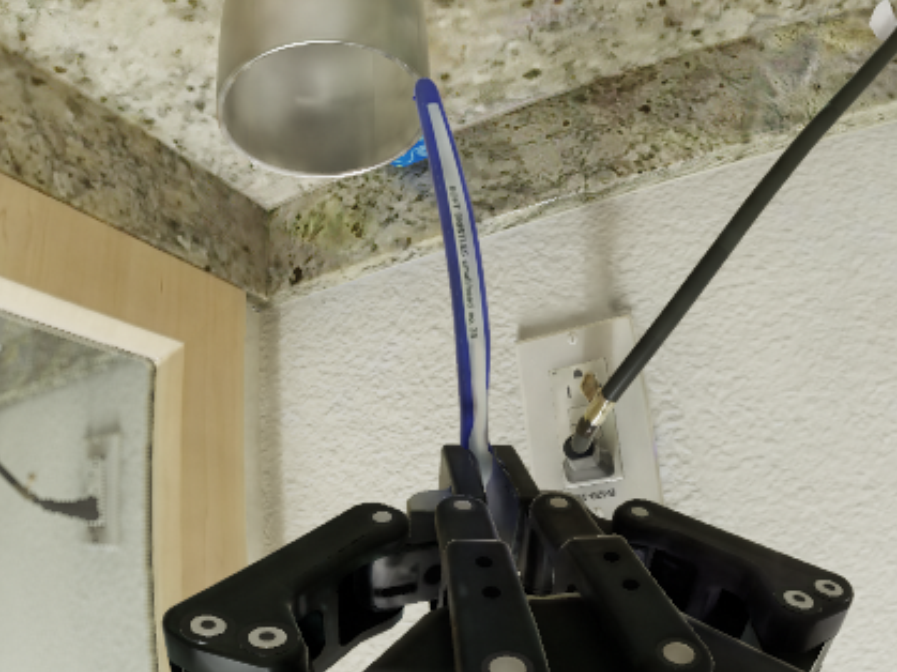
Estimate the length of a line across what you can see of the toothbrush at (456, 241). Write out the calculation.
Actual span ≈ 11.6 cm
Opposite edges: (434, 83), (489, 479)
Span in the image = √((489 - 434)² + (479 - 83)²) = 400 px
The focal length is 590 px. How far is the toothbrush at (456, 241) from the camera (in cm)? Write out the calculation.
Depth = focal length · actual span / span in the image = 590 · 11.6 / 400 = 17.1 cm
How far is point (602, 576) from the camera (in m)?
0.090
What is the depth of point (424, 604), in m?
0.320
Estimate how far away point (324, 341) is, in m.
0.410
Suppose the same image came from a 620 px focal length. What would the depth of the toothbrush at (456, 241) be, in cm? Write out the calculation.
Depth = focal length · actual span / span in the image = 620 · 11.6 / 400 = 18.0 cm
